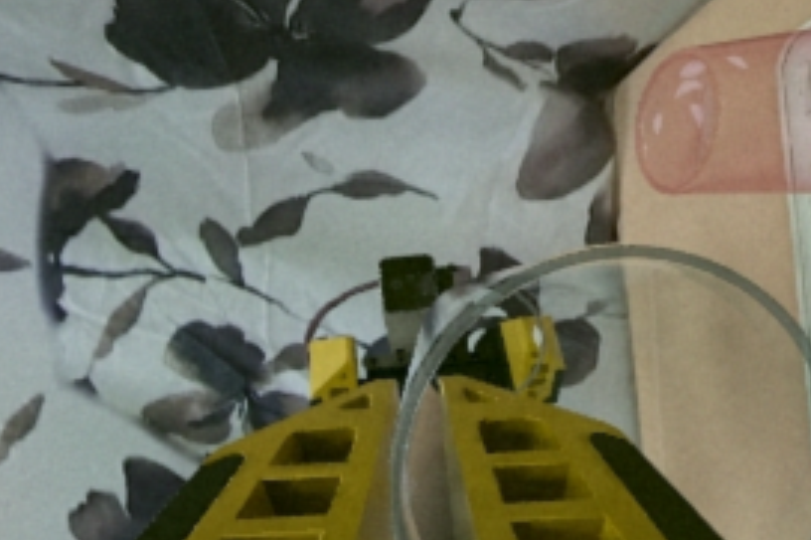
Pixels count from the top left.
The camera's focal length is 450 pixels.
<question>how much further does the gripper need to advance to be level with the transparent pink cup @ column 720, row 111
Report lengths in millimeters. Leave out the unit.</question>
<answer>119</answer>
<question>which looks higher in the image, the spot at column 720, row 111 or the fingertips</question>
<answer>the spot at column 720, row 111</answer>
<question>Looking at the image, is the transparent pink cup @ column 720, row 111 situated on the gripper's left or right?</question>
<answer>right</answer>
